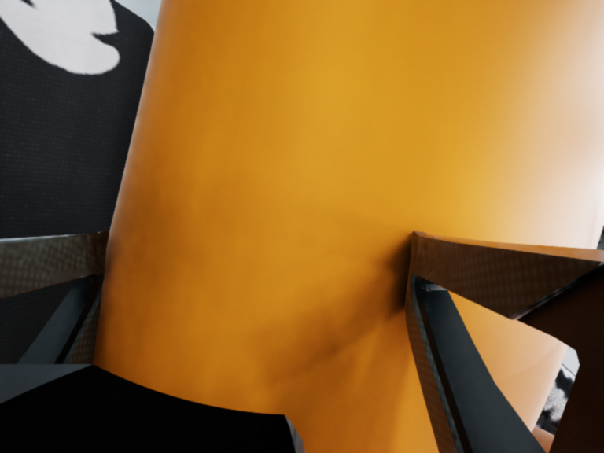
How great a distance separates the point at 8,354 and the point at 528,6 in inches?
9.15

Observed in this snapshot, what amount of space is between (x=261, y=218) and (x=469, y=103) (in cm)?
6.2

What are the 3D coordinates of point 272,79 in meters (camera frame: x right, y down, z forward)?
(-0.006, -0.031, 0.082)

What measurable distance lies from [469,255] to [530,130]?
0.260 ft

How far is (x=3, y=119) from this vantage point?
5.71 inches

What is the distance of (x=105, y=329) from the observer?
3.32 inches

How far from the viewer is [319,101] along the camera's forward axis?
84 millimetres

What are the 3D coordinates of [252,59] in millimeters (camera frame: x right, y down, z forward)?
(-10, -35, 82)

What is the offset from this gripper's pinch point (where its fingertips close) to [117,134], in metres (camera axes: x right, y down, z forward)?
(-0.073, -0.049, 0.081)

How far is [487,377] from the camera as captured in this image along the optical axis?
2.90 inches

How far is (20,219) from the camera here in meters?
0.158

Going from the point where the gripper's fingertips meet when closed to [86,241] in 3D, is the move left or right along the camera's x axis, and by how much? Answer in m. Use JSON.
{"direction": "left", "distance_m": 0.035}

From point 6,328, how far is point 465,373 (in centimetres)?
18.3

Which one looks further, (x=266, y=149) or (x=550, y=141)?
(x=550, y=141)

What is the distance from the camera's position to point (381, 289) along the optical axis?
92 mm

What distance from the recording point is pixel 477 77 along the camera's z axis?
3.99 inches

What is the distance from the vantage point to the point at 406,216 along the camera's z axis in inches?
3.69

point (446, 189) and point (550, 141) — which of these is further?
point (550, 141)

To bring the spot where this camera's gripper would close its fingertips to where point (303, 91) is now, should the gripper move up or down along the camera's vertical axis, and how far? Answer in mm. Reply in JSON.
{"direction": "up", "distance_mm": 36}

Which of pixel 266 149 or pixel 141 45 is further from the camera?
pixel 141 45

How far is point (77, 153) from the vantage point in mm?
167

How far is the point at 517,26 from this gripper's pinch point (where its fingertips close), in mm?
94

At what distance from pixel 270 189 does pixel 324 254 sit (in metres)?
0.018

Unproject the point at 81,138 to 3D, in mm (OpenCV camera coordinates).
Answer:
(-93, -37, 167)

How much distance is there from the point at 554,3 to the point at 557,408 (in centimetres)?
71.2

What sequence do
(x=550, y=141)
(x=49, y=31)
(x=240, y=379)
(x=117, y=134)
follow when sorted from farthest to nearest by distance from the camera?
1. (x=117, y=134)
2. (x=49, y=31)
3. (x=550, y=141)
4. (x=240, y=379)

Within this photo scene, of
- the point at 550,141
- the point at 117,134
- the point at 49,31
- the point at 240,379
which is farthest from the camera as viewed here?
the point at 117,134
